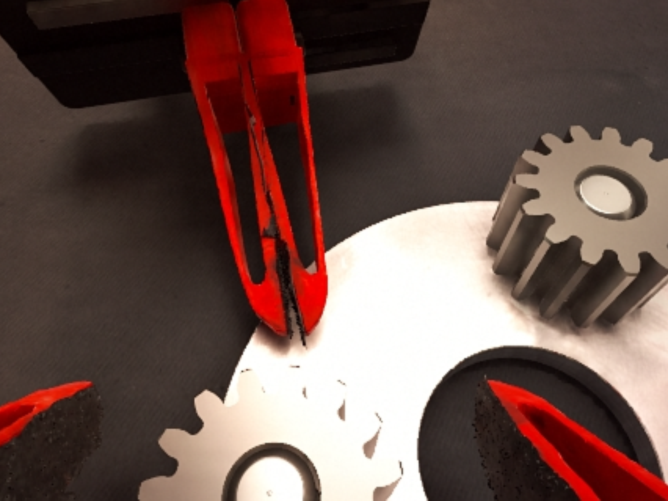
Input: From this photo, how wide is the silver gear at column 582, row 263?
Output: Approx. 4.4cm
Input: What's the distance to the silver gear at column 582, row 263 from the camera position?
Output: Approx. 10.4cm
